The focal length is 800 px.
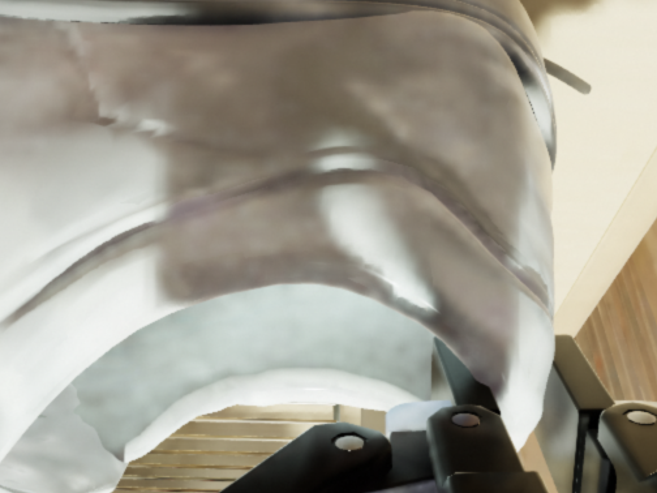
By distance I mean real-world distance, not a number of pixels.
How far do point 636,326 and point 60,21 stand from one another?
0.568 meters

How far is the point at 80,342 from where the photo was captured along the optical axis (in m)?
0.125

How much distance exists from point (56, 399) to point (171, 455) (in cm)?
43.1

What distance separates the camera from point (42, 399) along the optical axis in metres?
0.125

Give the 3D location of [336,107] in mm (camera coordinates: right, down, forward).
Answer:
(1, -23, 141)

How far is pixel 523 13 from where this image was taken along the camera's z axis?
17.7 cm

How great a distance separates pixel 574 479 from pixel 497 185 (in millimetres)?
53

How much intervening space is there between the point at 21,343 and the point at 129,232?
2.4 cm

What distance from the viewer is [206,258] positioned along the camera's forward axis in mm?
129

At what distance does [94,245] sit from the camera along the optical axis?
0.130 m

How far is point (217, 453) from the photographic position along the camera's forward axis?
19.20 inches

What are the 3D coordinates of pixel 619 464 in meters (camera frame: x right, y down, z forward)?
(0.042, 0.031, 0.111)

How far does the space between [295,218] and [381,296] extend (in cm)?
1.9

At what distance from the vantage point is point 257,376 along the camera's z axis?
0.189m

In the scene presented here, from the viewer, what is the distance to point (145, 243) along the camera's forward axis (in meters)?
0.129

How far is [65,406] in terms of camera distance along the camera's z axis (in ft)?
0.588

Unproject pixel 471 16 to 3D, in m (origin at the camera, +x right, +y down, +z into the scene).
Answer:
(0.028, -0.045, 0.163)
